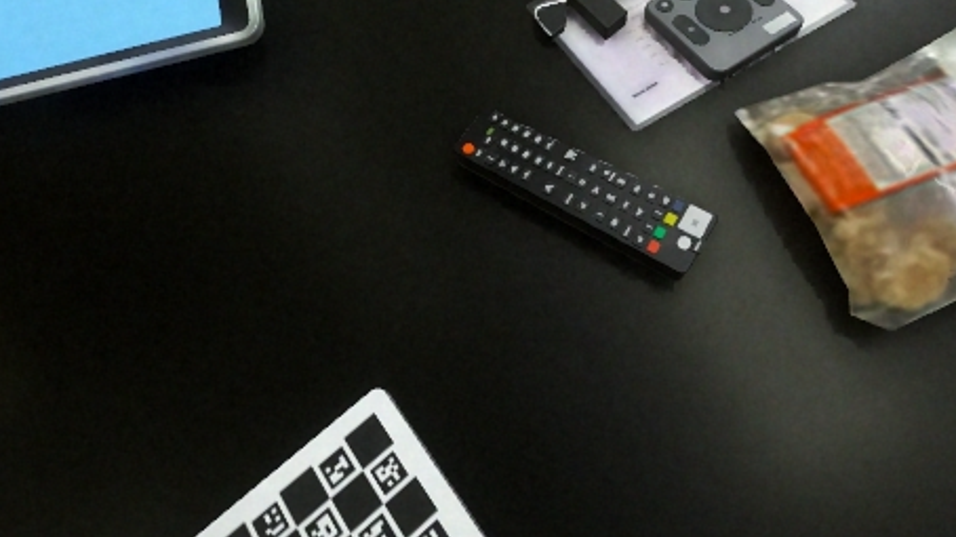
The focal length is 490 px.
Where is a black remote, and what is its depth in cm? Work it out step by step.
Location: (666, 234)
Endpoints: (465, 132), (701, 250)
Size in pixels = sqrt((701 - 465)^2 + (250 - 132)^2) = 264 px
True size: about 16.1 cm
Distance from the camera = focal length * true size / size in pixels = 490 * 16.1 / 264 = 29.9 cm
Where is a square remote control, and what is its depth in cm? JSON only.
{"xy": [714, 34], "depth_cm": 34.1}
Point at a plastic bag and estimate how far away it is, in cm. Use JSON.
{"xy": [921, 217], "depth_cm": 24.7}
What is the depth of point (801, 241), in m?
0.290
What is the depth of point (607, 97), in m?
0.342
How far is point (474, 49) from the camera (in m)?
0.373
